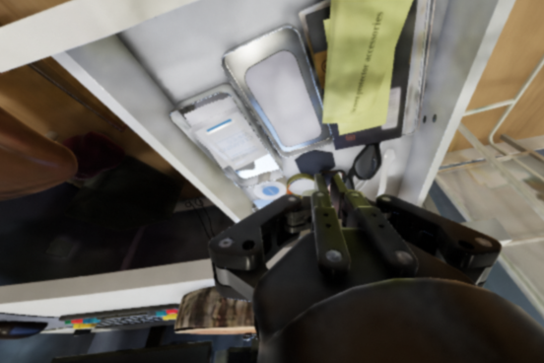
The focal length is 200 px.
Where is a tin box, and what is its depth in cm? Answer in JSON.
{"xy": [176, 114], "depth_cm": 23.6}
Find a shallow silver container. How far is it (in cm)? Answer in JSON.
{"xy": [272, 78], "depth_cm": 21.6}
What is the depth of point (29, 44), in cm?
10.8
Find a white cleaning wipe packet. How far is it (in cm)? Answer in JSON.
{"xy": [224, 108], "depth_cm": 22.9}
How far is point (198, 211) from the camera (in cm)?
138.8
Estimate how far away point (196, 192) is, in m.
1.393
